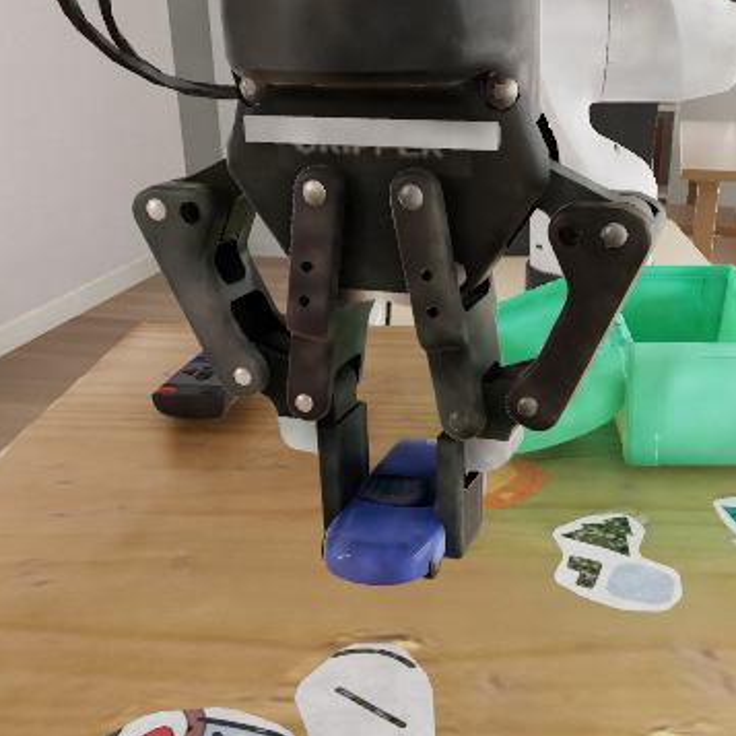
Query: does the blue car located at <396, 520> exceed 30 inches in distance from the camera
Options: Yes | No
Result: No
Query: Which one's further back, point <452, 252> or point <54, 629>?
Options: point <452, 252> | point <54, 629>
Result: point <54, 629>
Query: From the blue car located at <396, 520>, how far is point <572, 471>?
Options: 4 inches | 8 inches
Result: 8 inches
Query: Is the distance from the camera to point <184, 466> greater than the distance to point <431, 712>?
Options: Yes | No
Result: Yes
Query: When you look at this photo, can you tell me which of the two, point <99, 652> or point <572, 471>, is positioned farther away from the camera that took it?
Options: point <572, 471> | point <99, 652>
Result: point <572, 471>
Query: From the camera, how far is point <631, 207>?
Options: 19 inches | 9 inches
Result: 9 inches
Query: Tell me the distance between point <631, 207> and point <184, 466>.
Options: 115 inches | 25 inches | 12 inches | 54 inches
Result: 12 inches
